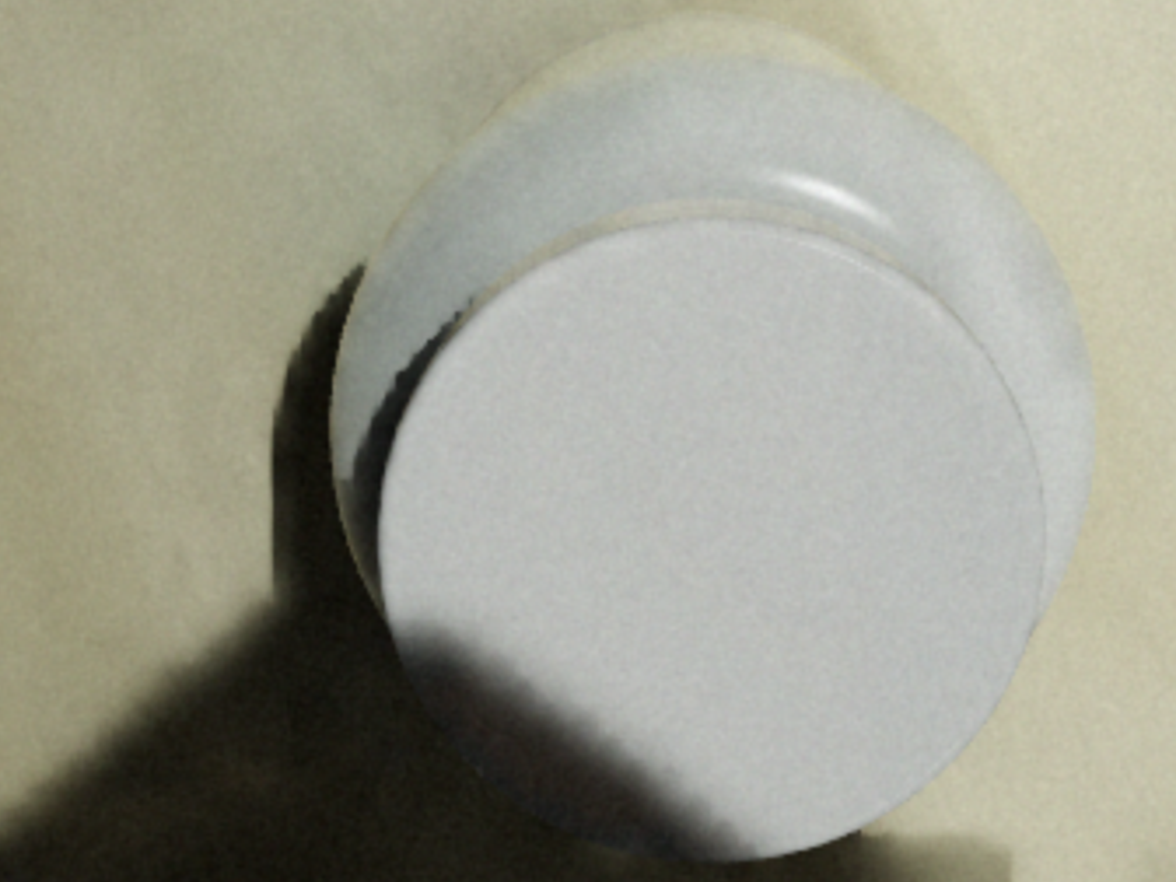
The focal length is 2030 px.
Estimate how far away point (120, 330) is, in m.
0.220
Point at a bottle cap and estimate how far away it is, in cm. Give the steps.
Location: (740, 586)
Edge pixels: (474, 769), (944, 299)
Size in pixels = √((944 - 474)² + (769 - 299)²) = 665 px
Actual size ≈ 4.0 cm
Depth = focal length × actual size / size in pixels = 2030 × 4.0 / 665 = 12.2 cm
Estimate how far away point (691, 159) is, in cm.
13.7
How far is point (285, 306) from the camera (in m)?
0.219
